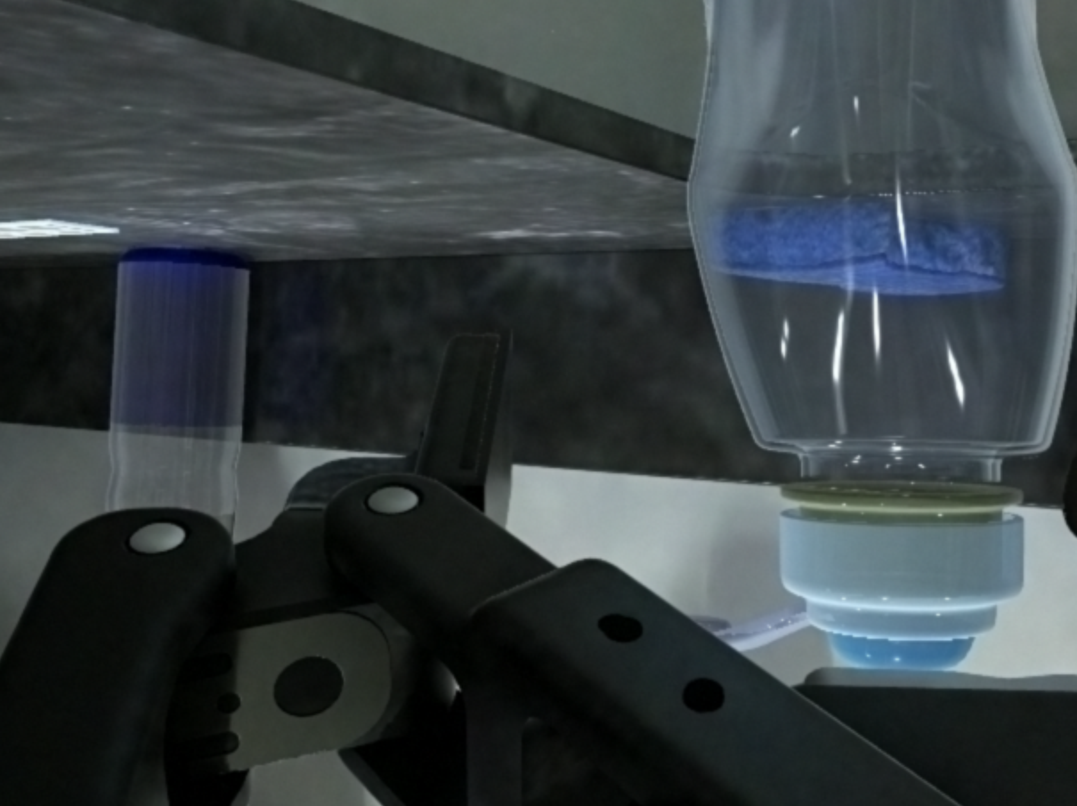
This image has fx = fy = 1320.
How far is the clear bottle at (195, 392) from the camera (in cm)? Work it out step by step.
Real span ≈ 6.4 cm
Edge pixels: (112, 388), (243, 395)
Span in pixels = √((243 - 112)² + (395 - 388)²) = 131 px
Distance from the camera = focal length · real span / span in pixels = 1320 · 6.4 / 131 = 64.5 cm
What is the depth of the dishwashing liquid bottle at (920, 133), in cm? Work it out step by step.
Real span ≈ 4.4 cm
Edge pixels: (696, 136), (1062, 132)
Span in pixels = √((1062 - 696)² + (136 - 132)²) = 366 px
Distance from the camera = focal length · real span / span in pixels = 1320 · 4.4 / 366 = 15.9 cm
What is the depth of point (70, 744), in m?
0.086
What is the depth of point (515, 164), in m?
0.372
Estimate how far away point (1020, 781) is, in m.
0.088
